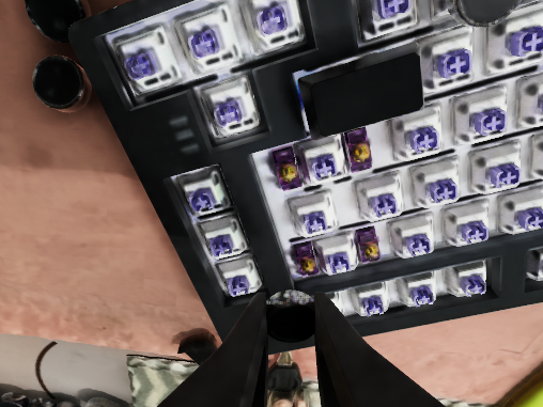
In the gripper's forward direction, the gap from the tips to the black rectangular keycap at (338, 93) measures 0.017 meters.
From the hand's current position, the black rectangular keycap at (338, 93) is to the right.
